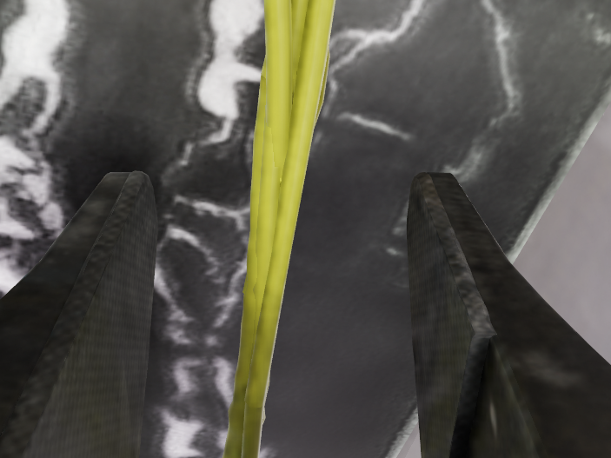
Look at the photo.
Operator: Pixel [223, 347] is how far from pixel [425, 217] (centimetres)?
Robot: 8.8
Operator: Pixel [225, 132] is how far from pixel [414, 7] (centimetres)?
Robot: 4.3
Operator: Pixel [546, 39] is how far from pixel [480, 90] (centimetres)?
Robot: 1.6
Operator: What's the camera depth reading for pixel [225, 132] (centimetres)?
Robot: 14.1
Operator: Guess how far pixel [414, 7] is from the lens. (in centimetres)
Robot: 13.3
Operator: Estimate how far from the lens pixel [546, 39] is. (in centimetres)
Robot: 14.3
